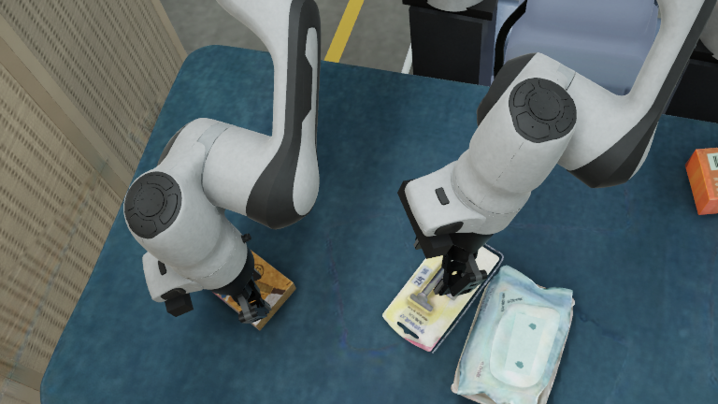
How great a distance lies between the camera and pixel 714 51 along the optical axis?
1242mm

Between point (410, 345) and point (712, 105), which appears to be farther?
point (712, 105)

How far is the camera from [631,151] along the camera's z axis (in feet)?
2.532

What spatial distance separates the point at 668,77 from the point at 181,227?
1.716ft

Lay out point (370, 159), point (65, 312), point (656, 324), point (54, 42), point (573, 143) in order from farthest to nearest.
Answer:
point (65, 312) → point (54, 42) → point (370, 159) → point (656, 324) → point (573, 143)

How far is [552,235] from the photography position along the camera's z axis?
3.795ft

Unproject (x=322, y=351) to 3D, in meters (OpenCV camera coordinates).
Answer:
(-0.055, 0.224, 1.114)

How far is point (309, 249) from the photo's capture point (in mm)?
1190

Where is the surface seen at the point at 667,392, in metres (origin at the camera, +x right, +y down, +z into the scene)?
(0.431, 0.265, 1.036)

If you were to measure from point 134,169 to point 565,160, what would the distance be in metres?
1.416

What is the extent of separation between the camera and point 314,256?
1.183 m

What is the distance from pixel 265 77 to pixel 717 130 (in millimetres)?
773

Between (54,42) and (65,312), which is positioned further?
(65,312)

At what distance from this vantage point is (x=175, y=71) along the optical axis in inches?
85.08

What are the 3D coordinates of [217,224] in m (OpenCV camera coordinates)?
(-0.161, 0.026, 0.842)

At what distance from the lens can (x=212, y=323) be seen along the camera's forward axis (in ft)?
3.779

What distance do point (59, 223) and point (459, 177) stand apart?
116.2cm

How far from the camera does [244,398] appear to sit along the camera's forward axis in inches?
43.08

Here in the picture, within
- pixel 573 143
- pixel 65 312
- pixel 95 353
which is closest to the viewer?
pixel 573 143

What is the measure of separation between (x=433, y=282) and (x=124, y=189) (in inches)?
42.48

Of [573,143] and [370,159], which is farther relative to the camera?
[370,159]

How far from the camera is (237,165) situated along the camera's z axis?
0.814 metres

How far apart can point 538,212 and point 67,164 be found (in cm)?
105.6
